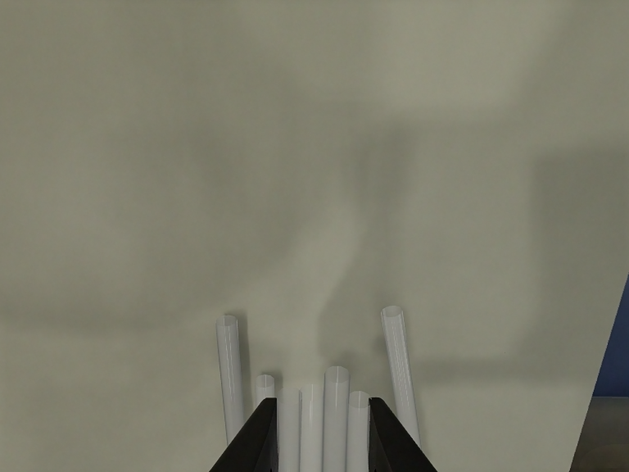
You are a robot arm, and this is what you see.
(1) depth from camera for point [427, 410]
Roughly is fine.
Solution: Roughly 14cm.
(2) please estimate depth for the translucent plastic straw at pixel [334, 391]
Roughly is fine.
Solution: Roughly 10cm.
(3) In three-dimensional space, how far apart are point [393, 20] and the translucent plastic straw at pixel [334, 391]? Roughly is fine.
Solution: Roughly 8cm.
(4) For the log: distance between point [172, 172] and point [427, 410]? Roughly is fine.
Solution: Roughly 10cm.
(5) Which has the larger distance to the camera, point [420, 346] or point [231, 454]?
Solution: Point [420, 346].
